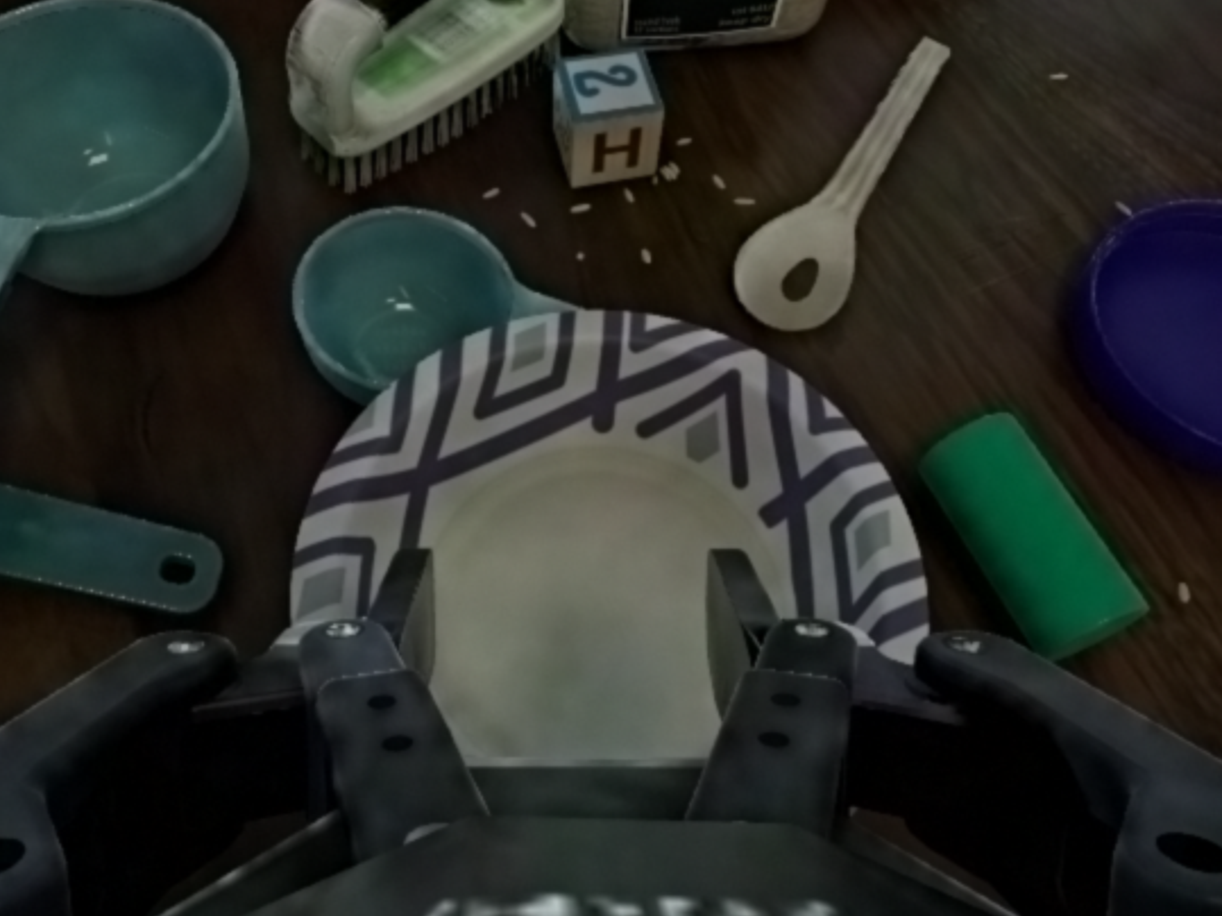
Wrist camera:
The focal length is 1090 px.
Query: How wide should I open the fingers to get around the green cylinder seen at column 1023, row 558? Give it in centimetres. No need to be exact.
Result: 3 centimetres.
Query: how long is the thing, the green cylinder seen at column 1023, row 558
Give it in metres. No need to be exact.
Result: 0.06 metres.
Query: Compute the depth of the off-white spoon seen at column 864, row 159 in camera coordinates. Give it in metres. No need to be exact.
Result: 0.37 metres.
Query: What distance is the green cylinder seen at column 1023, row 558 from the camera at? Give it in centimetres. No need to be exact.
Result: 27 centimetres.
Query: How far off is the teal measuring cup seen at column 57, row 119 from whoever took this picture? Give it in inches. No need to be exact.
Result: 14 inches.
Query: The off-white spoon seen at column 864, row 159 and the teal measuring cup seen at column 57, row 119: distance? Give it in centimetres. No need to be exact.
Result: 27 centimetres.
